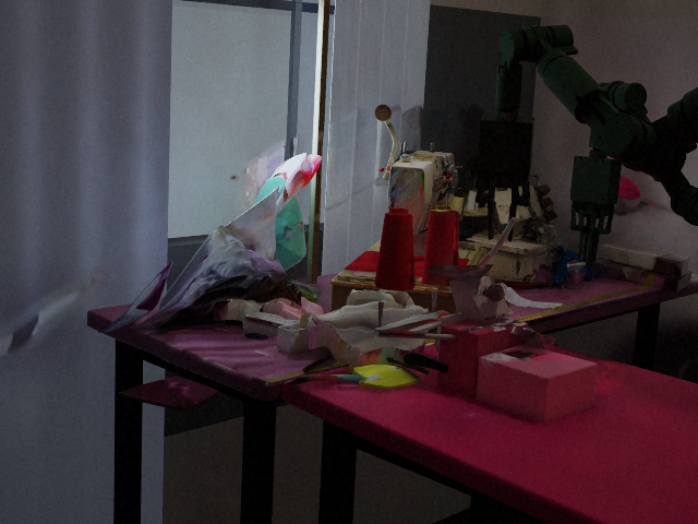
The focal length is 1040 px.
Q1. If I drew a straight line from the whitish triangular sheet at [261, 239] to the beige-grey box at [675, 266], how long would it be? Report lengths in feet. A rough figure will do. Use a full sentence.
A1. A string stretched from the whitish triangular sheet at [261, 239] to the beige-grey box at [675, 266] would measure 3 ft.

Q2. Which of the beige-grey box at [675, 266] and the whitish triangular sheet at [261, 239] is the camera farther from? Use a full sentence.
A2. Depth comparison of the beige-grey box at [675, 266] and the whitish triangular sheet at [261, 239]: the farther is the beige-grey box.

Q3. Taking depth into account, what's the distance between the clear plastic bag at [235, 269] and pixel [516, 108]? Report lengths in feet. A rough figure will do. Use a full sentence.
A3. The clear plastic bag at [235, 269] and pixel [516, 108] are 2 ft apart.

Q4. does the clear plastic bag at [235, 269] exceed 8 ft in distance from the camera
Yes or no?
A4. No.

Q5. Distance, pixel [356, 309] to pixel [591, 203]? Report lengths in feet. A rough figure will do. Use a full sentence.
A5. distance from pixel [356, 309] to pixel [591, 203] is roughly 2 ft

Q6. Estimate the distance between the camera and the pink cloth scrap at [278, 310]. Report lengths in feet. A rough figure will do. Use a full sentence.
A6. The distance between the camera and the pink cloth scrap at [278, 310] comes out to 6 ft.

Q7. Guess how far pixel [531, 134] is from the lens. Report lengths in feet. A rough figure will do. Use a full sentence.
A7. Measured from the camera, pixel [531, 134] is 6 ft away.

